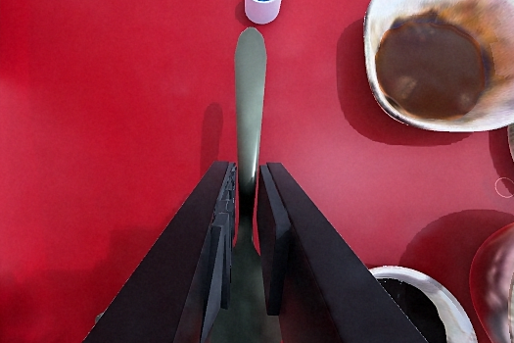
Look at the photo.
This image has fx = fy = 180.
what is distance of the white dish at x=483, y=52 to the camera
[cm]
It's 14 cm away.
Gripper-to-white dish at x=483, y=52 alignment offset, please. [cm]
The move is 18 cm to the right and 8 cm up.
